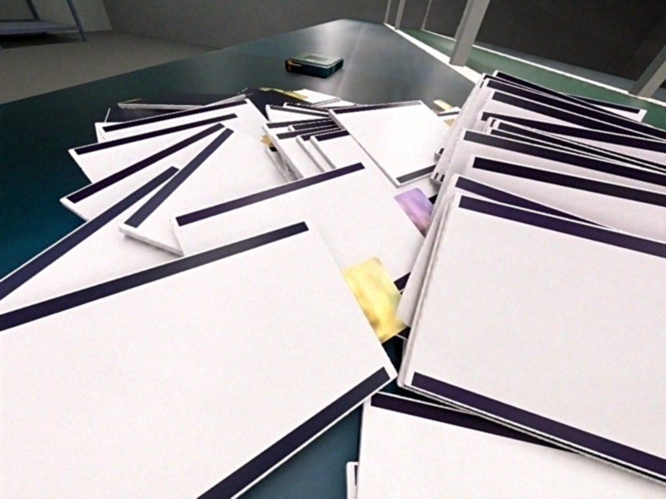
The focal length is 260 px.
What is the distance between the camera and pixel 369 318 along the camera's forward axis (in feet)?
0.21

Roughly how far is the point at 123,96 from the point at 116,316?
0.729 ft

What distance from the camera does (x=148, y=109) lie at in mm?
161

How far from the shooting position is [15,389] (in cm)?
4.1

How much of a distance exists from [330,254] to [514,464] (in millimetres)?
58

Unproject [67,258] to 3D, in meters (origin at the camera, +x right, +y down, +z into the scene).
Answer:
(-0.058, 0.002, 0.057)

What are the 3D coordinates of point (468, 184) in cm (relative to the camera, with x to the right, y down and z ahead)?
(3.5, -1.7, 6.8)

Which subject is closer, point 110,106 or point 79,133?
point 79,133

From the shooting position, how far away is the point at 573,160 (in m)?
0.08

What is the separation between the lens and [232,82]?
0.26m

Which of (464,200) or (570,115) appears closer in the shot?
(464,200)

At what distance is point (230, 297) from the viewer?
0.186 ft

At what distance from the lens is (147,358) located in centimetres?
4.8

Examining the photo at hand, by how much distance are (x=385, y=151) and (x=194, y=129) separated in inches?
3.08

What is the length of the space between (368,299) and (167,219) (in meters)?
0.06

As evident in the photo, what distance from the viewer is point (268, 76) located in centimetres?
29.8

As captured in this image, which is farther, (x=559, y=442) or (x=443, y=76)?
(x=443, y=76)
